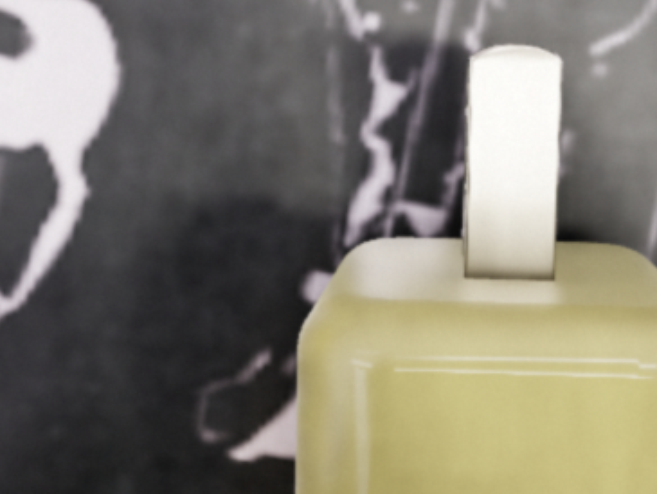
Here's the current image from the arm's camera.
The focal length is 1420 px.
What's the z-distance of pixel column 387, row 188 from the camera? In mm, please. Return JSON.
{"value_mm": 125}

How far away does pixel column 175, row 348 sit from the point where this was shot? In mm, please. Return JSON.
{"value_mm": 128}

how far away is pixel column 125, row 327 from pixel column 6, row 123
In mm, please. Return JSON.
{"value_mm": 21}

